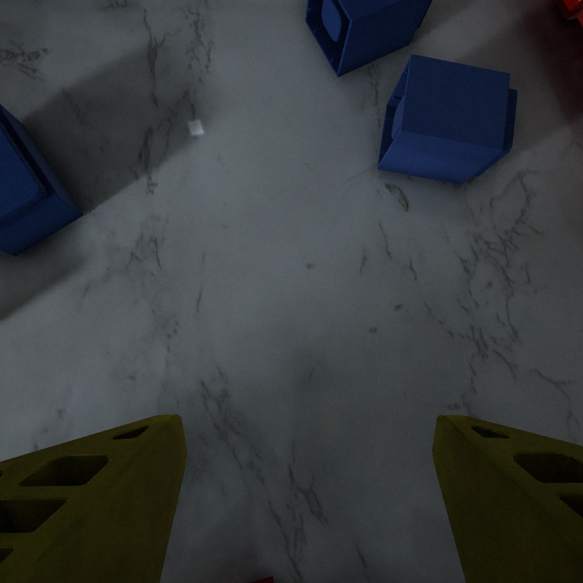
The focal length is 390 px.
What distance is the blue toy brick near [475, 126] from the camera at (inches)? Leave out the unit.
6
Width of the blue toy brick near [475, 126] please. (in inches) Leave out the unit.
2
